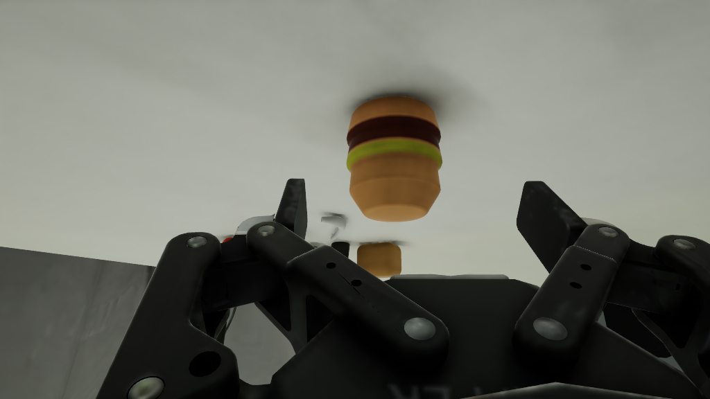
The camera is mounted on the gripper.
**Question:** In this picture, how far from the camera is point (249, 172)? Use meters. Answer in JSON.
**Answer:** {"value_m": 0.331}

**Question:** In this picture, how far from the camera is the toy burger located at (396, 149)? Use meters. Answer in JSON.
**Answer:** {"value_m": 0.206}

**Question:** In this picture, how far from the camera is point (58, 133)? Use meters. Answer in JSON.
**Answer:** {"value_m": 0.266}

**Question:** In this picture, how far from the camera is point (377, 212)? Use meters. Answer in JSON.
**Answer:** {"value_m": 0.215}

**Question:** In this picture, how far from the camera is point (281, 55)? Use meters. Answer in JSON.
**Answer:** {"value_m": 0.187}

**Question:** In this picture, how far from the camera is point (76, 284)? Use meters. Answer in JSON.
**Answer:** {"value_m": 1.338}

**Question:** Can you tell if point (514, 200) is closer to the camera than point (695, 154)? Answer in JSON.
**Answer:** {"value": false}

